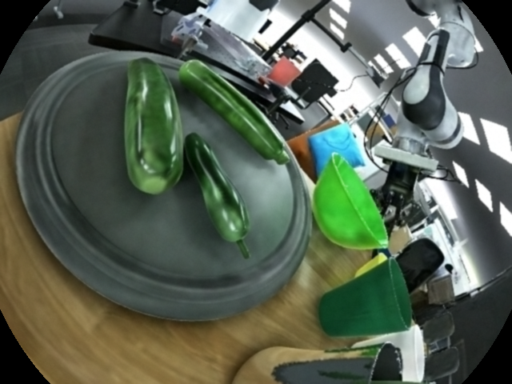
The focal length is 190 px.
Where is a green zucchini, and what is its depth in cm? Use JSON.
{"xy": [244, 117], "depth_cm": 21.7}
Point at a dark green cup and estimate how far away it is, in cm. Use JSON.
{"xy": [340, 310], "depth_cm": 14.3}
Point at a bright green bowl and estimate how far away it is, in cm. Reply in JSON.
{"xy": [362, 226], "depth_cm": 18.9}
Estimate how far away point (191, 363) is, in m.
0.076
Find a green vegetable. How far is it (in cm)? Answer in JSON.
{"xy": [230, 206], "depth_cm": 12.9}
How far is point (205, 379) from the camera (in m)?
0.073
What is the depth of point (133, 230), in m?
0.099
